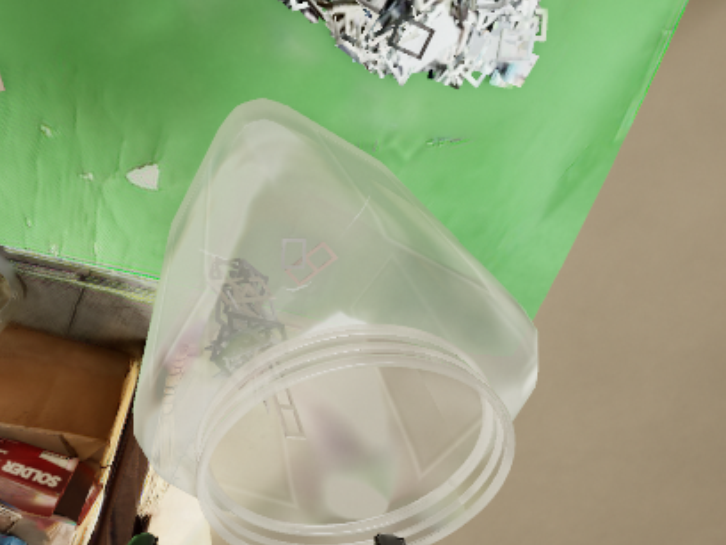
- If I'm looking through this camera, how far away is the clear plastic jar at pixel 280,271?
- 10.7 cm.
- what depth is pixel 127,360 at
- 74.8 cm.
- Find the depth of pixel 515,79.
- 27.9 cm.
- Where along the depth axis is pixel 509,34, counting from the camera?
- 26.5 cm.
